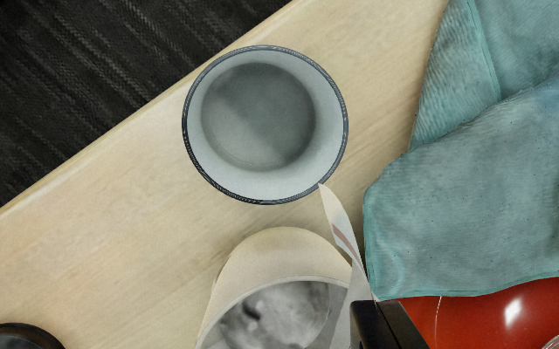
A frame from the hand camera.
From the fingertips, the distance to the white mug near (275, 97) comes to 0.21 meters.
